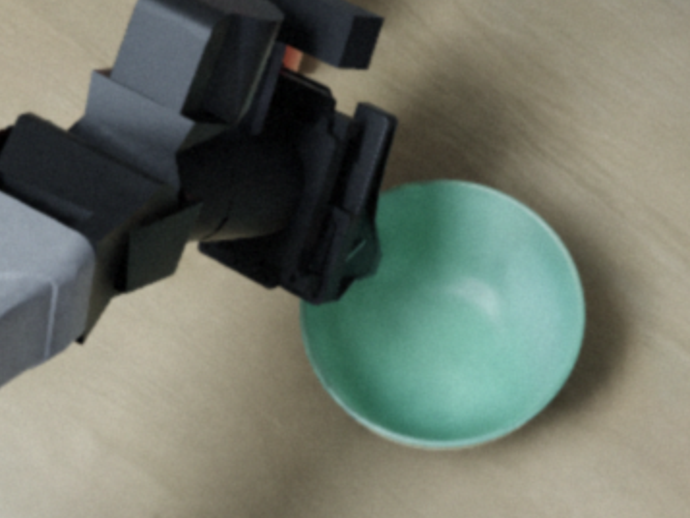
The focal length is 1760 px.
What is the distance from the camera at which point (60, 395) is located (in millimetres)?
984

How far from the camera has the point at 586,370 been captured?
97.9 cm

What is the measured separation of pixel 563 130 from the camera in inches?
40.83

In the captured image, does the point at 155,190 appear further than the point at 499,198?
No

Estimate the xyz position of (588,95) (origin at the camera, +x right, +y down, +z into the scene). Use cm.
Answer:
(14.5, -9.8, 104.5)

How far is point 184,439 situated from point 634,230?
284 millimetres

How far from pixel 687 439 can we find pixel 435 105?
0.249 m

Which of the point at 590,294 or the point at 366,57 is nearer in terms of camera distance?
the point at 366,57

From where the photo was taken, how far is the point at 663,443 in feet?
3.155

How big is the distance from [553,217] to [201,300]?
8.20 inches

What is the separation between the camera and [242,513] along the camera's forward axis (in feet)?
3.131

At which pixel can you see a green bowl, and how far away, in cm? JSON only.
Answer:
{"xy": [435, 306], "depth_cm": 99.1}

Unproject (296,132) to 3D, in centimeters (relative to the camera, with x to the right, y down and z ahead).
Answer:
(-2.3, -6.0, 84.2)

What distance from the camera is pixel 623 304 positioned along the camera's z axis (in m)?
0.994

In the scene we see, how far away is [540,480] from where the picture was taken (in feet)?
3.136

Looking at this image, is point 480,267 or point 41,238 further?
point 480,267

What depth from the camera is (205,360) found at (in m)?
0.989

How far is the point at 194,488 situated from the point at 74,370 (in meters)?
0.097
